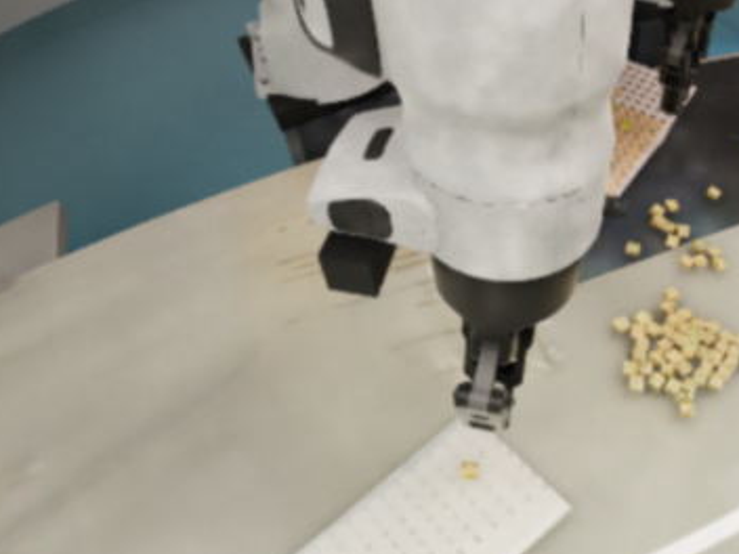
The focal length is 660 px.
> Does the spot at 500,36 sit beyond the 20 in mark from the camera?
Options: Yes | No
No
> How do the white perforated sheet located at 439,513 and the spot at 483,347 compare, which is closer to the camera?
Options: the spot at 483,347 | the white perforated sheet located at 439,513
the spot at 483,347
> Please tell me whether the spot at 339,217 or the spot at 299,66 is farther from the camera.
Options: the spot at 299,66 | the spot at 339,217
the spot at 299,66
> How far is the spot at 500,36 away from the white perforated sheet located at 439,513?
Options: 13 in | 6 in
13 in
